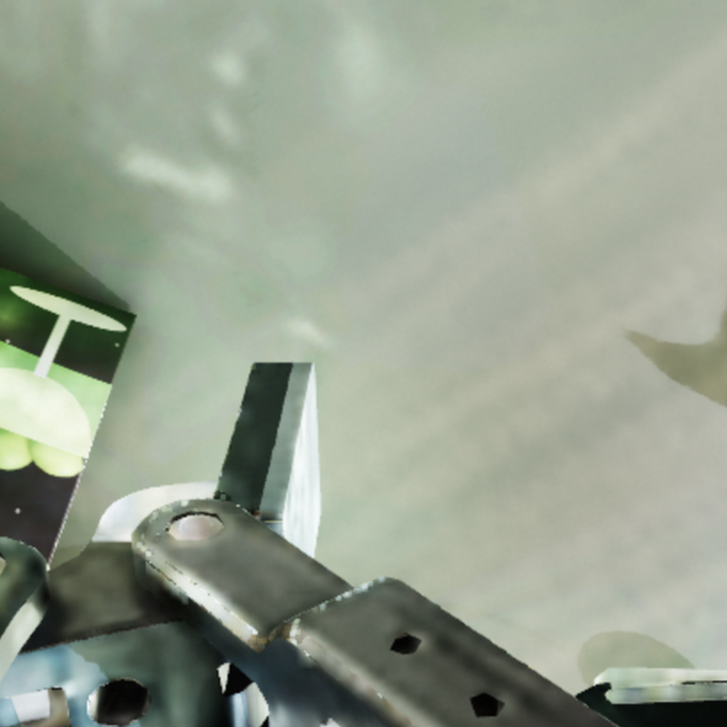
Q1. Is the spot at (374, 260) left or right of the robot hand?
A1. Left.

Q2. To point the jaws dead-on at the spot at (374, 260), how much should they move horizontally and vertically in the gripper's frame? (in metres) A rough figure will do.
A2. Left 0.04 m, down 0.05 m.

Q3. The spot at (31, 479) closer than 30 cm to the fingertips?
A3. Yes.

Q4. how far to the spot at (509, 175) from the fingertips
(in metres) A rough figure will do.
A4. 0.20 m.

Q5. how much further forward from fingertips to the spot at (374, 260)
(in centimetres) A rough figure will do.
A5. 20 cm.

